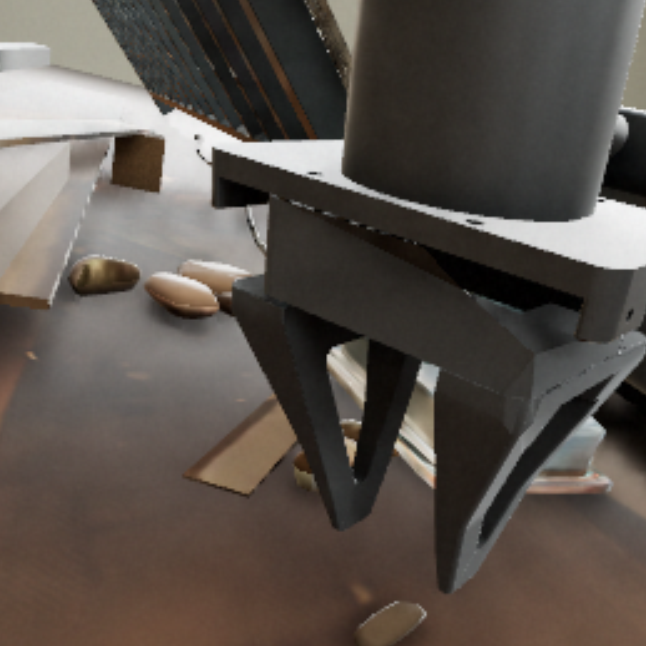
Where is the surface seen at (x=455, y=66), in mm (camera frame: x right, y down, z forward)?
(25, -44, 144)

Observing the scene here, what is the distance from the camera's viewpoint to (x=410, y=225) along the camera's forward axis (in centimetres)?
15.0

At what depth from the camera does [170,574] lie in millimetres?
238

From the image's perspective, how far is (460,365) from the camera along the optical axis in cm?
14.6

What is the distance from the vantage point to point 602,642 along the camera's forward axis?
0.240 metres

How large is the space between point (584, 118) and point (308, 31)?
618mm

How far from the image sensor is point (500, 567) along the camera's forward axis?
0.277 m

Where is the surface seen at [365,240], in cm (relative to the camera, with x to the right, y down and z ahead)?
(1.0, -1.5, 15.9)

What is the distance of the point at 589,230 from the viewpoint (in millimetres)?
151

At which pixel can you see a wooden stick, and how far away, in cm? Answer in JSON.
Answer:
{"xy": [265, 452], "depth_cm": 33.1}

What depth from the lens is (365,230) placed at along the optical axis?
0.156 meters

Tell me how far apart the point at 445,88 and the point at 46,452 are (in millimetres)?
222

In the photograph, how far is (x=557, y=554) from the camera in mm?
295
